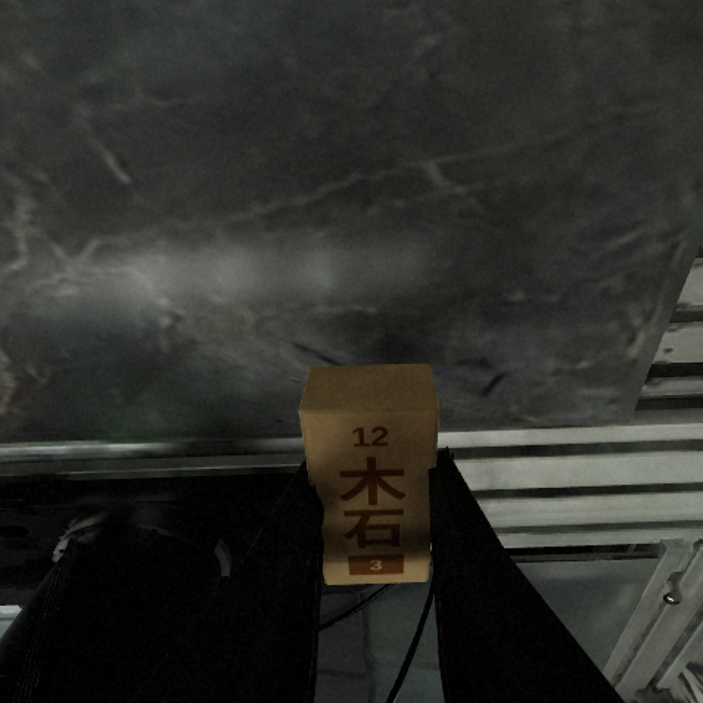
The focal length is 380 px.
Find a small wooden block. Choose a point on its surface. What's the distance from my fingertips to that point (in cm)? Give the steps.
Where the fingertips would meet: pixel (373, 482), depth ≈ 9.7 cm
Small wooden block: pixel (347, 406), depth ≈ 7.5 cm
Ahead = object depth - fingertip depth = 7.5 - 9.7 = -2.2 cm
Right of the fingertips ≈ -0.5 cm
Down from the fingertips ≈ -2.4 cm
Distance = √(ahead² + right² + down²) = √((-2.2)² + (-0.5)² + (-2.4)²) = 3.3 cm
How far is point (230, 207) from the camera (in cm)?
12.8
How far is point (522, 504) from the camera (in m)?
0.20
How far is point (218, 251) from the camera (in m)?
0.14
